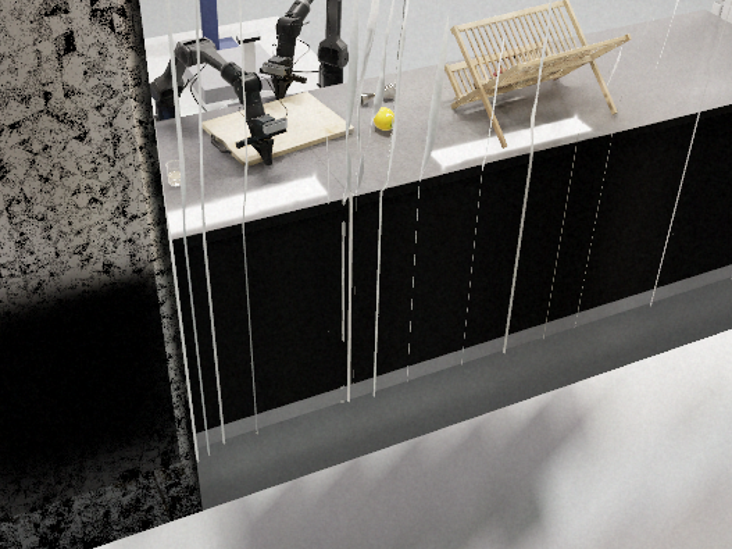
Straight-line distance, the dish rack @ (x=522, y=78) to the surface at (x=270, y=253)?
=> 0.95 m
Straight-line distance, the surface at (x=500, y=168) to the surface at (x=202, y=375)?
=> 1.06 m
Straight-line distance, the surface at (x=518, y=203) to the surface at (x=331, y=68)?
=> 0.82 m
